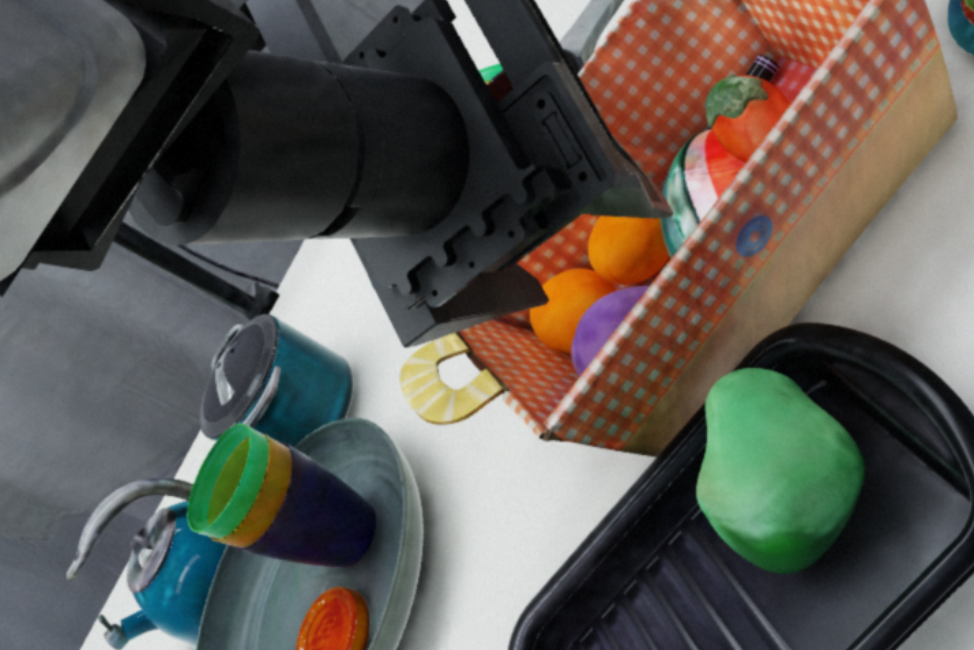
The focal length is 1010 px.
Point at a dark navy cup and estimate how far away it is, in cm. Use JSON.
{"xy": [322, 506], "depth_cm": 67.2}
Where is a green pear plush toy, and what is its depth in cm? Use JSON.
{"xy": [808, 495], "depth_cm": 39.9}
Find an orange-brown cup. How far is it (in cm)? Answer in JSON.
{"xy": [282, 472], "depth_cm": 65.9}
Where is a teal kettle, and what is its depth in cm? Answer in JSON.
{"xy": [170, 592], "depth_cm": 79.8}
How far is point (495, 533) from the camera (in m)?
0.618
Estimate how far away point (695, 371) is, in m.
0.488
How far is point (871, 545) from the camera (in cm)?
42.2
